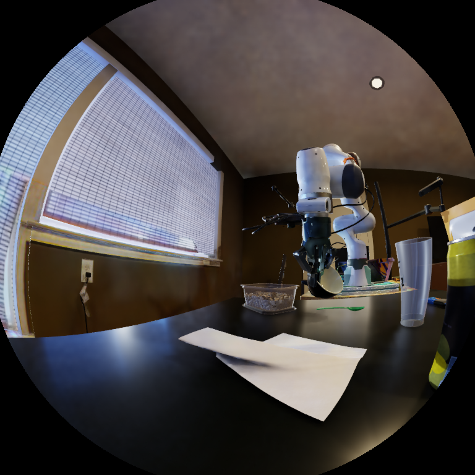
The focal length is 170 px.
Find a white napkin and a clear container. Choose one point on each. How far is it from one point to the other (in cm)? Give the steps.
White napkin: at (318, 371), depth: about 13.7 cm
Clear container: at (254, 292), depth: about 53.1 cm
Gap in the image plane: about 4.4 cm
Depth gap = 53.1 - 13.7 = 39.4 cm
Distance = sqrt(gap in the image plane^2 + depth gap^2) = sqrt(4.4^2 + 39.4^2) = 39.6 cm
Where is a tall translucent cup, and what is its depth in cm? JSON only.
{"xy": [412, 307], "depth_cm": 18.7}
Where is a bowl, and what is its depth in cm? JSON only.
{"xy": [331, 285], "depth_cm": 44.7}
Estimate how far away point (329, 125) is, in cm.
149.7
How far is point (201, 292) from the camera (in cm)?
156.6
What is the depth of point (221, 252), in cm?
200.2
